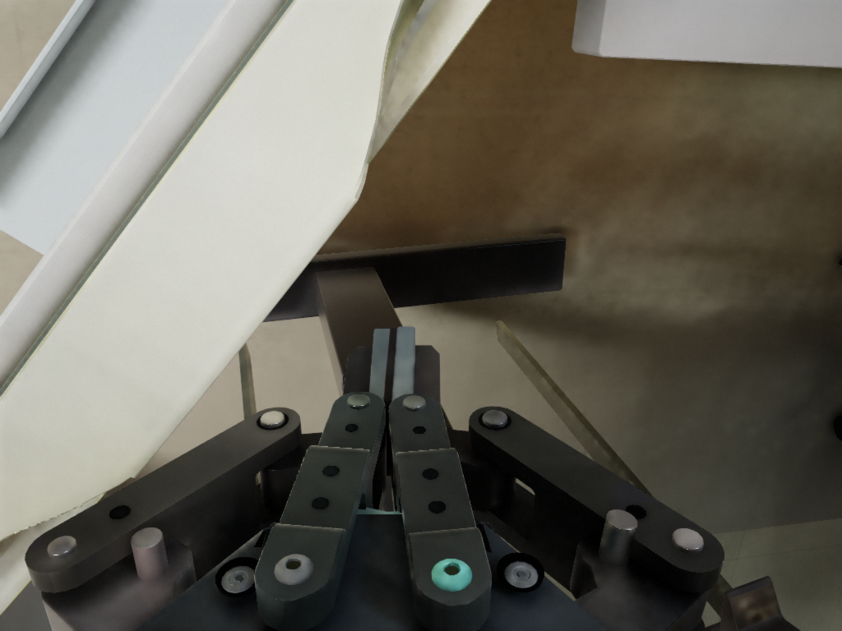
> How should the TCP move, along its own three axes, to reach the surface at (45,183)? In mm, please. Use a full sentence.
Move the gripper 272 mm to the left, 55 mm down and 346 mm forward.
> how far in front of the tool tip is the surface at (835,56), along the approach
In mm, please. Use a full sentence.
Measured along the approach axis, the fingertips are short of the surface at (835,56) by 171 mm.
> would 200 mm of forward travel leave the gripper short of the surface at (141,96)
Yes
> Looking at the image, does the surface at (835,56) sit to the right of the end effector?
Yes
